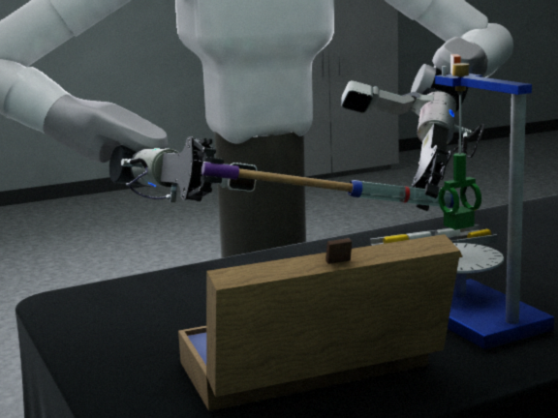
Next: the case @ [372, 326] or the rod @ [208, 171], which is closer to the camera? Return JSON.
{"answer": "case"}
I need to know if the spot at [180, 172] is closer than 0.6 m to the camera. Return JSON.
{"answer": false}
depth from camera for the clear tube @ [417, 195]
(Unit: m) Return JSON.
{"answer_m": 1.27}
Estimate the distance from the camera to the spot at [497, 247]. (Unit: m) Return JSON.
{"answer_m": 1.39}
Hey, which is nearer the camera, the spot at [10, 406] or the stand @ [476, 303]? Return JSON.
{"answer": "stand @ [476, 303]"}
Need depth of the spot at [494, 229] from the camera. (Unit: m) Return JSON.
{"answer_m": 1.48}
